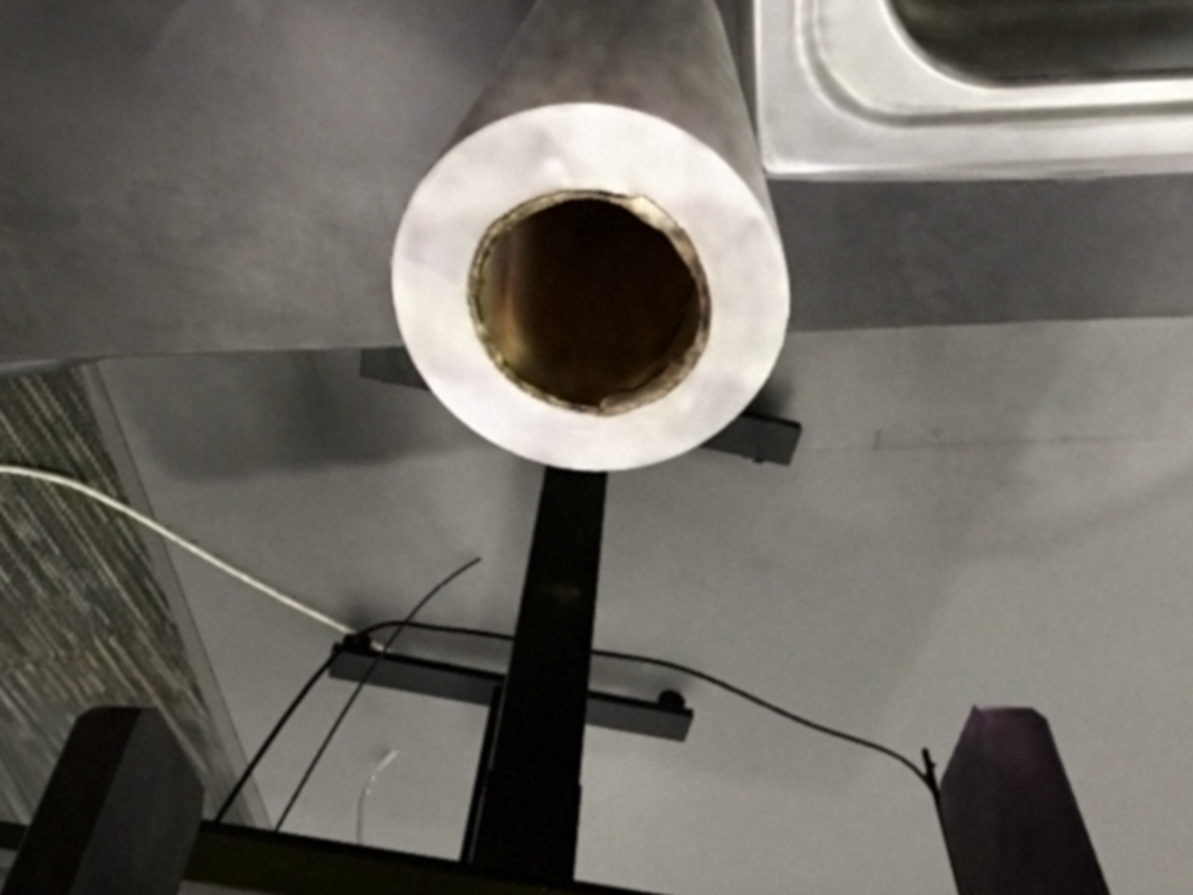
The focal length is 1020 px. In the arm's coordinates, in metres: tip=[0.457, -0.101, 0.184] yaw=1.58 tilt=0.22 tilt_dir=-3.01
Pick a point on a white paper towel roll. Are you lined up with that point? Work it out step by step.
White paper towel roll: pixel (545, 313)
Spot straight below the gripper: (636, 94)
Offset right in the image: about -0.013 m
Offset up in the image: about 0.002 m
Image right, in the arm's axes = (cos(yaw), sin(yaw)) = (cos(1.58), sin(1.58)) = (-0.009, 1.000)
Image up, in the arm's axes = (-sin(yaw), cos(yaw)) = (-1.000, -0.009)
Move = offset right * image right + offset up * image up = -0.013 * (-0.009, 1.000) + 0.002 * (-1.000, -0.009) = (-0.002, -0.013) m
New position = tip + move = (0.457, -0.101) + (-0.002, -0.013) = (0.455, -0.114) m
Length of the move = sqrt((-0.002)^2 + (-0.013)^2) = 0.013 m
Lined up (within 0.02 m)? 0.013 < 0.02, so yes
